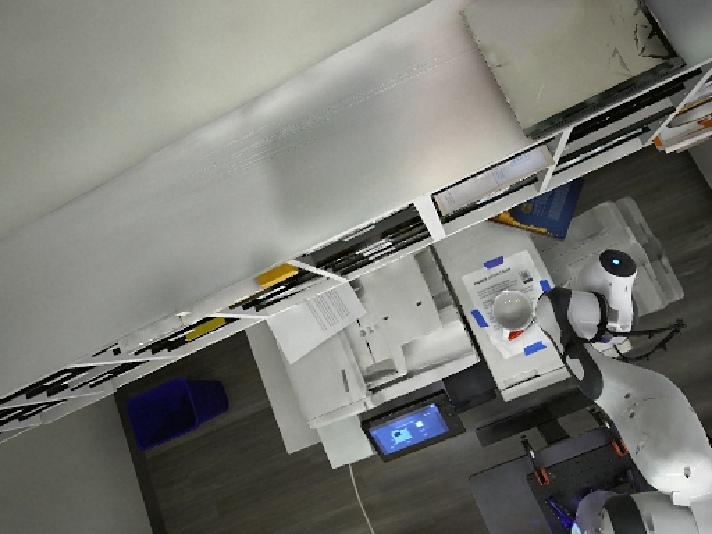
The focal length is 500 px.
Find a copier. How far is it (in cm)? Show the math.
Pixel: (360, 358)
Edge pixels: (289, 376), (453, 304)
Size in pixels = sqrt((453 - 289)^2 + (376 - 304)^2) = 179 px
True size ≈ 54.1 cm
Depth = focal length * true size / size in pixels = 500 * 54.1 / 179 = 151.1 cm
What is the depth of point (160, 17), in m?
0.683
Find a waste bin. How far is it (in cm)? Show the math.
Pixel: (198, 410)
Edge pixels: (165, 382), (187, 432)
Size in pixels = sqrt((187 - 165)^2 + (432 - 382)^2) = 55 px
True size ≈ 27.4 cm
Depth = focal length * true size / size in pixels = 500 * 27.4 / 55 = 249.1 cm
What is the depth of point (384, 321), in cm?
150.2
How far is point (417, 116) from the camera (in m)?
0.846
